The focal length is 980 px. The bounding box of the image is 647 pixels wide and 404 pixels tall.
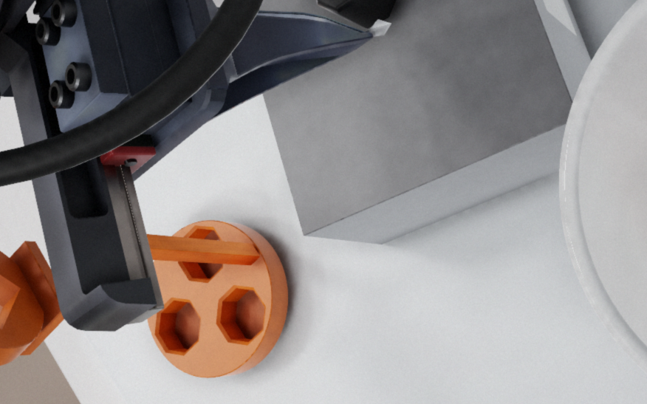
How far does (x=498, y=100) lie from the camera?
253 mm

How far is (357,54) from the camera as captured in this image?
10.84 inches

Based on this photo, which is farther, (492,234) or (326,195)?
(492,234)

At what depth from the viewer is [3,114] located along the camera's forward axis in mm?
500

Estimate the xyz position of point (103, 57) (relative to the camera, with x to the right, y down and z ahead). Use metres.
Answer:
(-0.039, -0.026, 0.175)

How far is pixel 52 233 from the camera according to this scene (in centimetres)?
18.5

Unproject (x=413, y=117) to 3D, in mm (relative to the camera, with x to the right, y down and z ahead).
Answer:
(24, -23, 265)

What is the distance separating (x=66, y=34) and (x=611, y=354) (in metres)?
0.182

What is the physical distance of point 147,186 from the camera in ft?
1.229

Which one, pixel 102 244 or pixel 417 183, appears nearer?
pixel 102 244

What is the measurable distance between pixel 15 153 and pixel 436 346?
0.205 meters

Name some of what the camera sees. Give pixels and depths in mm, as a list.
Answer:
- carrier (230,311): 341 mm

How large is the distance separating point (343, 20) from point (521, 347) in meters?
0.112

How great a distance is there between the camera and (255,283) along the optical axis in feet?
1.082

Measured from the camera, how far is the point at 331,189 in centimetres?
27.6

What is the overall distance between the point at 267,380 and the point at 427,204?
0.313 ft

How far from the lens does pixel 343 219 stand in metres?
0.274

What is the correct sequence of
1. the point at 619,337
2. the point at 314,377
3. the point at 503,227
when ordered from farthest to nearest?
the point at 314,377 → the point at 503,227 → the point at 619,337
